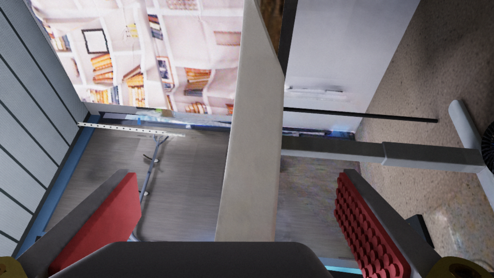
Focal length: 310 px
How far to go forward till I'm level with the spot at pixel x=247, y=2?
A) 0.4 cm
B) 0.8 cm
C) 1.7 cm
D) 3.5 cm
D)
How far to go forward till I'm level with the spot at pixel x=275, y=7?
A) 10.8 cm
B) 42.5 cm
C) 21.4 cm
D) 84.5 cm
C)
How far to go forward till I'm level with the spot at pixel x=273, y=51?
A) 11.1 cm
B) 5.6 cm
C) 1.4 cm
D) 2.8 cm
C)
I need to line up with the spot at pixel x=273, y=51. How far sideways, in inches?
right: 0.6 in
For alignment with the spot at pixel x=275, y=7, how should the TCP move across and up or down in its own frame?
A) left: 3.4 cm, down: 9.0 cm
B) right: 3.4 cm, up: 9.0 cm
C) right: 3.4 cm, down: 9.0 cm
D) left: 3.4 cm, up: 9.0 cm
B)
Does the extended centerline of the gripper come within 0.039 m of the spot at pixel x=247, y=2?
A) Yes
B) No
B)
